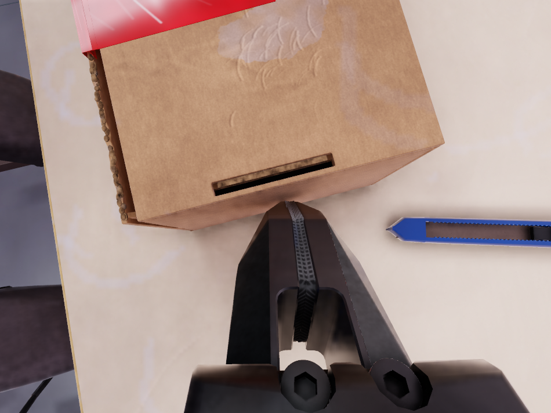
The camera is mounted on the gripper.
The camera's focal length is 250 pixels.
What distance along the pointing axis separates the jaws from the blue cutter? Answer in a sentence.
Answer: Depth-wise, along the approach, the blue cutter lies in front of the fingers by 0.2 inches.
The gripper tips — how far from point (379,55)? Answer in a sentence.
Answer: The gap between the jaw tips and point (379,55) is about 2.3 inches.
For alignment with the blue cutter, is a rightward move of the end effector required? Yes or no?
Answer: Yes
